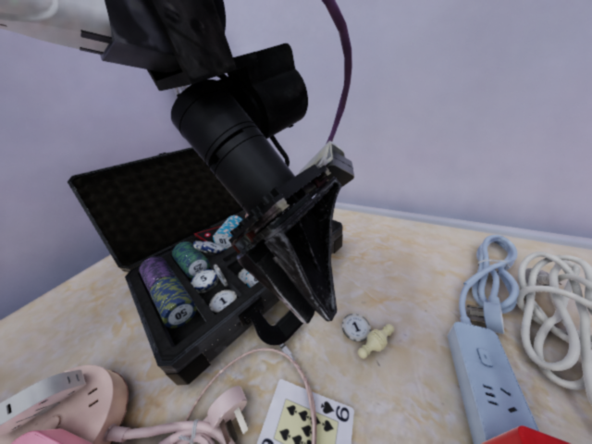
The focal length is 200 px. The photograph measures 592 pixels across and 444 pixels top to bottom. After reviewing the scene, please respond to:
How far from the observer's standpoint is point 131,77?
500 millimetres

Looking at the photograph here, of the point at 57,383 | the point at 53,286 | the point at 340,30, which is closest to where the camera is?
the point at 340,30

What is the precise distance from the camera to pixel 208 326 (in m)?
0.243

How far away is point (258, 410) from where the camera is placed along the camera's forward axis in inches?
8.76

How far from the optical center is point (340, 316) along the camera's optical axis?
30.3cm

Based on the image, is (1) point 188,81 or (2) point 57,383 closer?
(1) point 188,81

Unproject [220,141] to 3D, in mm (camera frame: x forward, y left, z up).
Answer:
(157, 59, 63)

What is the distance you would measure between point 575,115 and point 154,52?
569 millimetres

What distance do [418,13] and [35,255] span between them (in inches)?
33.16

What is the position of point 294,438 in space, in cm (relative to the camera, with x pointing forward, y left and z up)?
(20.1, 0.1, -21.6)

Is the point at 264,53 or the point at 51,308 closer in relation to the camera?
the point at 264,53

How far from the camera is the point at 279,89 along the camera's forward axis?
18.5 centimetres

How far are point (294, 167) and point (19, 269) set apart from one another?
62.2cm

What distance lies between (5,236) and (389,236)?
0.747 meters

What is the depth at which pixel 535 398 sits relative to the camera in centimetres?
21.3

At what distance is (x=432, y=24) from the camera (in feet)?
1.092

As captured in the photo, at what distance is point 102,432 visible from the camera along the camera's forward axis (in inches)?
7.75
